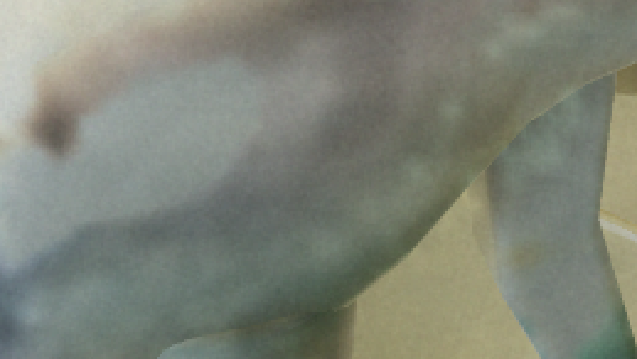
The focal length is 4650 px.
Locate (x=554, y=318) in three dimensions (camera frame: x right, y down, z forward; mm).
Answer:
(24, 14, 478)

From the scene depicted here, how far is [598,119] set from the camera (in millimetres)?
462

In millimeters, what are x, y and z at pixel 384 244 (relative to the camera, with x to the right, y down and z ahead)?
(6, 6, 452)

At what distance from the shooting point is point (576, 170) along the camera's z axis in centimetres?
46.6

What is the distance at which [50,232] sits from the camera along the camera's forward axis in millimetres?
434

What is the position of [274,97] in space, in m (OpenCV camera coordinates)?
(-0.004, -0.008, 0.433)

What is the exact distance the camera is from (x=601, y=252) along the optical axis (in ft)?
1.56

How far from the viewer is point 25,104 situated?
42.7 cm

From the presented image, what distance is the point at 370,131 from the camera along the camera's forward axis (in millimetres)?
440

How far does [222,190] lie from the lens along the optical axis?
17.20 inches

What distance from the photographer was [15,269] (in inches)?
17.17

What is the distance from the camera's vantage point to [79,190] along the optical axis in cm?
43.1
